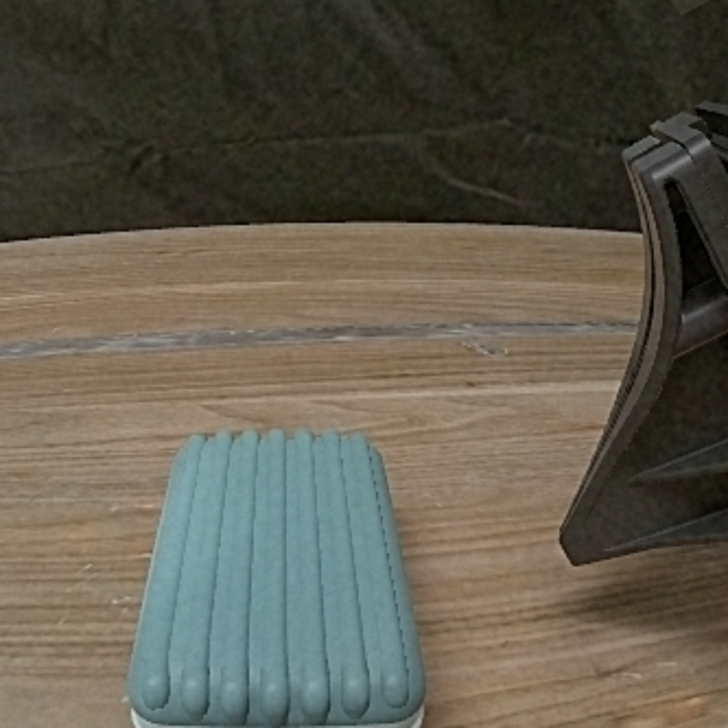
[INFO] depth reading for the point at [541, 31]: 64.5 cm
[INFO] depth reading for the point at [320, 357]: 38.7 cm
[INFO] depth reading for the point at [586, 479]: 18.4 cm
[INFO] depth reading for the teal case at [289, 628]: 15.4 cm
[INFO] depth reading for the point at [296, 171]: 64.1 cm
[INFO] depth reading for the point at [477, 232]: 64.5 cm
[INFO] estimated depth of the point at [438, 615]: 21.7 cm
